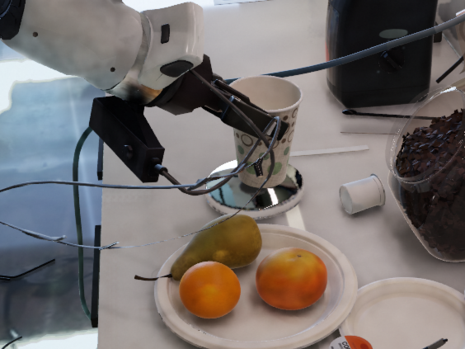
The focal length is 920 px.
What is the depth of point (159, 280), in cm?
101.5
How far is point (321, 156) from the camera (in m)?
1.270
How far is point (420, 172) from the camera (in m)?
1.024
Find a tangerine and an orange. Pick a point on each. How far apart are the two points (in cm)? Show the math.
Tangerine: at (218, 285), depth: about 95.8 cm
Orange: at (290, 279), depth: about 96.6 cm
Offset across the image: about 7.5 cm
Depth offset = 96.6 - 95.8 = 0.8 cm
Distance = sqrt(offset across the image^2 + depth offset^2) = sqrt(7.5^2 + 0.8^2) = 7.5 cm
